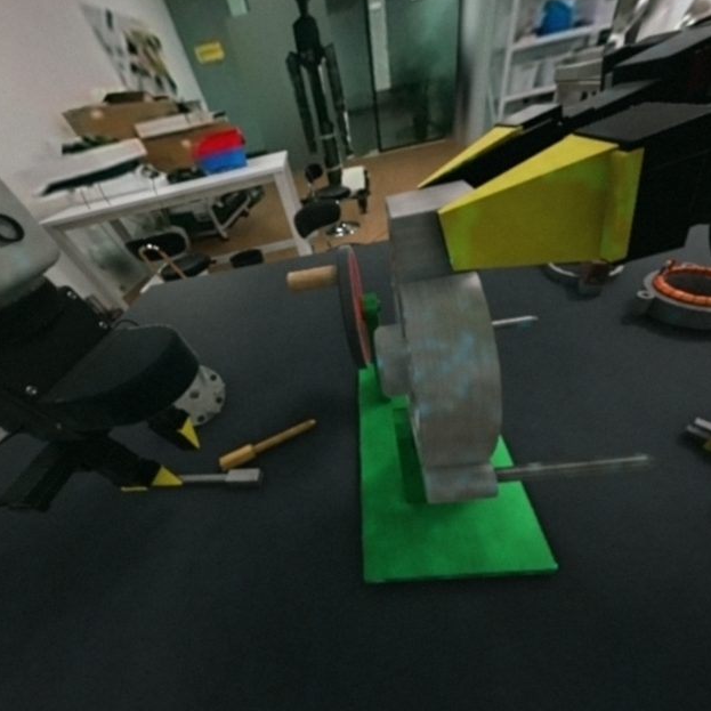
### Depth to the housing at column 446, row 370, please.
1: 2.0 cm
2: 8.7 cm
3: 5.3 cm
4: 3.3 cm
2: 8.7 cm

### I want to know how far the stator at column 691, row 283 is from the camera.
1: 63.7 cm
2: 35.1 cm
2: 35.1 cm

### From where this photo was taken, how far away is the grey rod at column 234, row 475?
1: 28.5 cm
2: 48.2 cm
1: 28.5 cm

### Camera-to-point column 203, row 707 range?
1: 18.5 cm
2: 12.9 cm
1: 18.5 cm

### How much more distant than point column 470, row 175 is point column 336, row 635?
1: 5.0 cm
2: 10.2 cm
2: 10.2 cm

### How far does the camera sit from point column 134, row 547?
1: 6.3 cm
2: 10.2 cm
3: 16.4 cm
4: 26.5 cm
4: 26.5 cm

